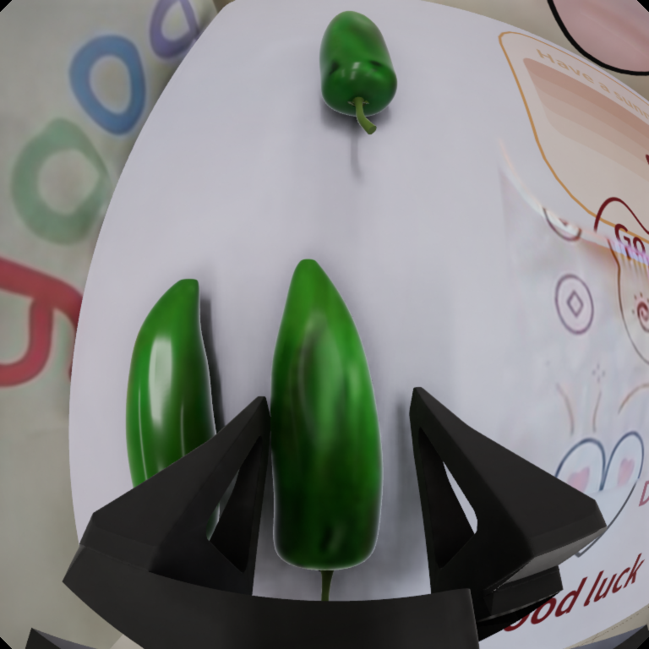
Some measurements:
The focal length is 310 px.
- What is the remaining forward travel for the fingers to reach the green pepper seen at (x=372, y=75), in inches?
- Close to 3 inches.
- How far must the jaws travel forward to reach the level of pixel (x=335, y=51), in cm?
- 10 centimetres forward.
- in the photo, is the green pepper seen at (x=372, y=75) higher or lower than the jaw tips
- The green pepper seen at (x=372, y=75) is higher in the photo.
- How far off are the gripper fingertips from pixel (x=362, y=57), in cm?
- Looks like 17 centimetres.
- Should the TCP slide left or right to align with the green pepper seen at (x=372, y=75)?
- Going by the photo, right.
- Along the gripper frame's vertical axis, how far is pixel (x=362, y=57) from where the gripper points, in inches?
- It's 6 inches up.
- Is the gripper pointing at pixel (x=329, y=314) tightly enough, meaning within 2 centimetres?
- No
